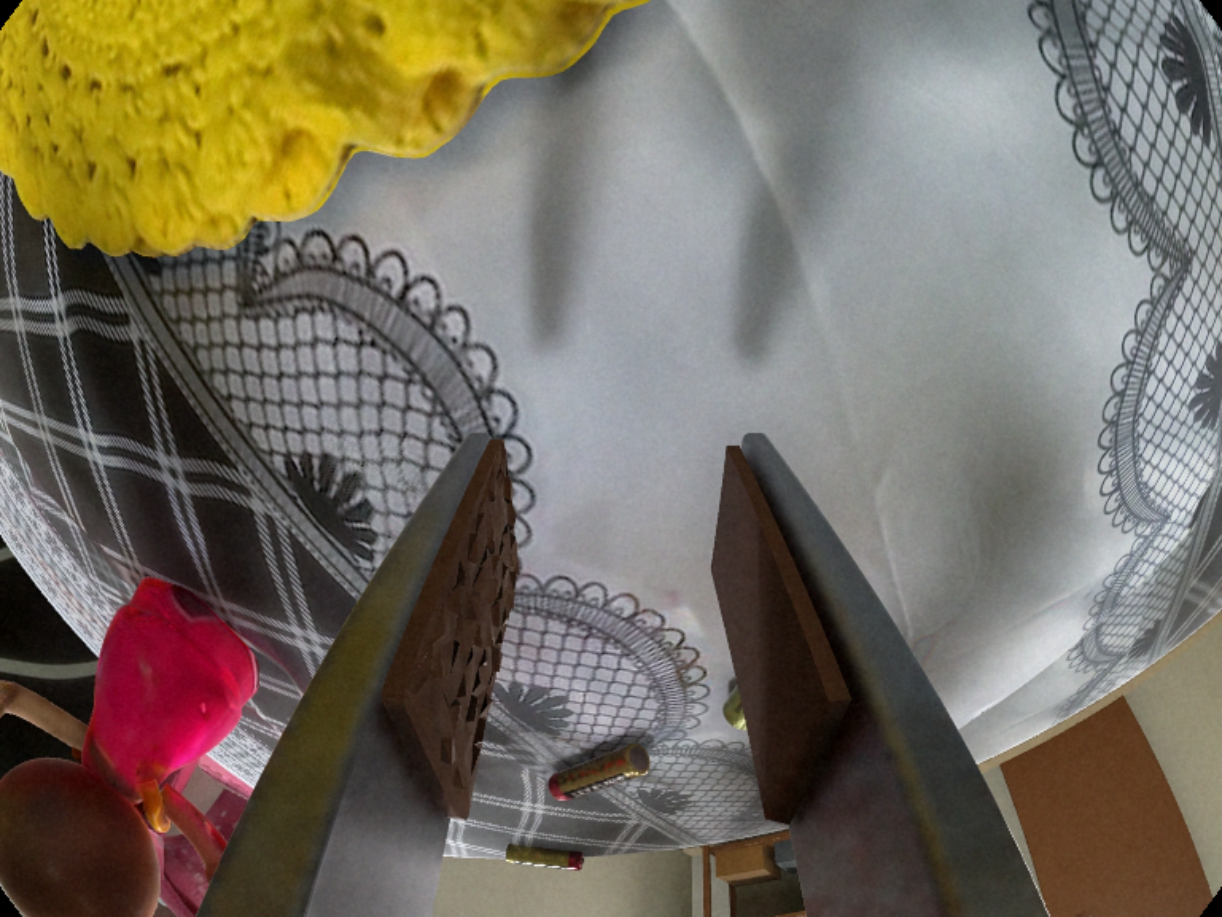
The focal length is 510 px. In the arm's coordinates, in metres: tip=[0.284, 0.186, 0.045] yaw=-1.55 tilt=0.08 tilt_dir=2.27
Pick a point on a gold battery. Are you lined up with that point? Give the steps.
Gold battery: pixel (614, 766)
Going straight down, the gripper lands at: (624, 421)
Gap right in the image ≈ -0.001 m
Gap up in the image ≈ -0.138 m
Image right, in the arm's axes = (cos(yaw), sin(yaw)) = (cos(-1.55), sin(-1.55)) = (0.021, -1.000)
Image up, in the arm's axes = (-sin(yaw), cos(yaw)) = (1.000, 0.021)
Move = gap right * image right + gap up * image up = -0.001 * (0.021, -1.000) + (-0.138) * (1.000, 0.021) = (-0.138, -0.002) m
Goal = tip + move = (0.284, 0.186) + (-0.138, -0.002) = (0.146, 0.184) m
Distance to move = sqrt((-0.138)^2 + (-0.002)^2) = 0.138 m
Lined up (within 0.02 m)? 0.138 >= 0.02, so no
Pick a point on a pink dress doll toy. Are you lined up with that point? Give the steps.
Pink dress doll toy: pixel (143, 664)
Going straight down, the gripper lands at: (624, 421)
Gap right in the image ≈ -0.180 m
Gap up in the image ≈ -0.084 m
Image right, in the arm's axes = (cos(yaw), sin(yaw)) = (cos(-1.55), sin(-1.55)) = (0.021, -1.000)
Image up, in the arm's axes = (-sin(yaw), cos(yaw)) = (1.000, 0.021)
Move = gap right * image right + gap up * image up = -0.180 * (0.021, -1.000) + (-0.084) * (1.000, 0.021) = (-0.088, 0.178) m
Goal = tip + move = (0.284, 0.186) + (-0.088, 0.178) = (0.196, 0.364) m
Distance to move = sqrt((-0.088)^2 + 0.178^2) = 0.199 m
Lined up (within 0.02 m)? 0.199 >= 0.02, so no
